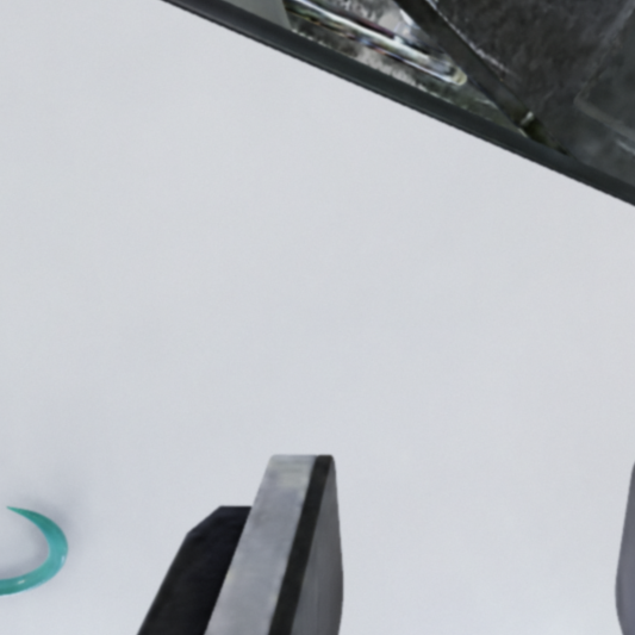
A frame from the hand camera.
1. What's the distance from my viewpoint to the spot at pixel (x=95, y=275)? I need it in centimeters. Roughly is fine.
Around 28 cm.
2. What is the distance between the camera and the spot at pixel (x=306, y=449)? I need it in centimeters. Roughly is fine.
Around 35 cm.
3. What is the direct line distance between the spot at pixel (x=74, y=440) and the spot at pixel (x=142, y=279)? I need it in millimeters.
Around 86 mm.
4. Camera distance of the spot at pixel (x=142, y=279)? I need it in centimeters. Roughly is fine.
Around 29 cm.
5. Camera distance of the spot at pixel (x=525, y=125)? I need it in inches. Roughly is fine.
Around 35 in.
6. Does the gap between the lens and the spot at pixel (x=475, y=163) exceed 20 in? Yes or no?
No.
